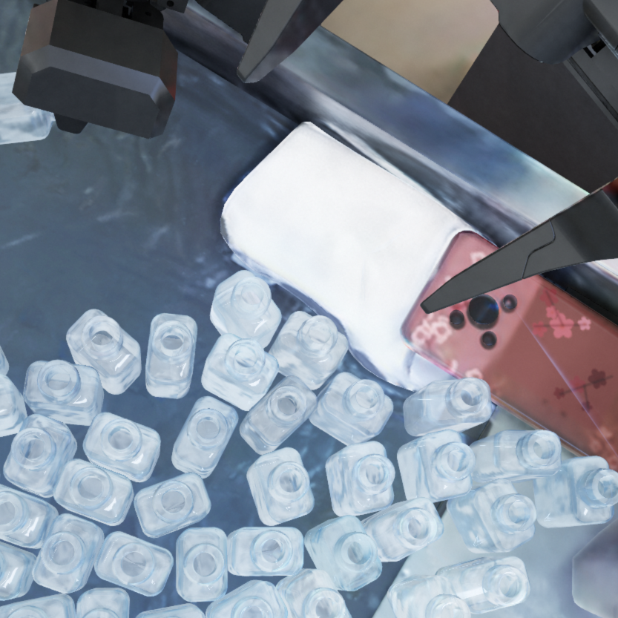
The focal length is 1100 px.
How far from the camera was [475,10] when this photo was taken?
1497mm

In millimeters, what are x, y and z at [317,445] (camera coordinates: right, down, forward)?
(5, 76, 612)

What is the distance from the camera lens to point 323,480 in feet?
1.996

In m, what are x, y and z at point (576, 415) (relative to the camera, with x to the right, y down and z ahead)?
(0.152, 0.060, 0.620)

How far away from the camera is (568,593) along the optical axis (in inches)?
23.99

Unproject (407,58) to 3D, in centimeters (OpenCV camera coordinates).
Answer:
(13.2, -33.3, 146.6)

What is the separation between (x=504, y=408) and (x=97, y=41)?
0.308 m

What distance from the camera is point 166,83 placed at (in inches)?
17.71

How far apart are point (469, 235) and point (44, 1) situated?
28.1 centimetres

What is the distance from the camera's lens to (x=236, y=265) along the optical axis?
2.064ft

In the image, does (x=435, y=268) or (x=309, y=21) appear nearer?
(x=309, y=21)

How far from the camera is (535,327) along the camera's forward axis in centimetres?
62.6

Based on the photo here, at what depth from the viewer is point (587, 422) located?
0.620 m

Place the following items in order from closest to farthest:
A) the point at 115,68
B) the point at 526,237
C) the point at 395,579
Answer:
the point at 526,237 < the point at 115,68 < the point at 395,579

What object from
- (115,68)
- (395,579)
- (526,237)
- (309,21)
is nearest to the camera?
(526,237)

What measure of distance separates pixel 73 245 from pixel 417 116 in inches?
8.02

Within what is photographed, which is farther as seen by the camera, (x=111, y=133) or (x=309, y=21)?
(x=111, y=133)

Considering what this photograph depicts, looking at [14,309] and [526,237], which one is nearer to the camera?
[526,237]

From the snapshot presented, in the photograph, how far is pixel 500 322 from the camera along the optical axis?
0.622 m

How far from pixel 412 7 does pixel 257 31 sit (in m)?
1.208

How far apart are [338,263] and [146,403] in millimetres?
131

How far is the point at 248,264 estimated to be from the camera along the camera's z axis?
62.1cm

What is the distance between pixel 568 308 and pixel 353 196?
0.460 ft
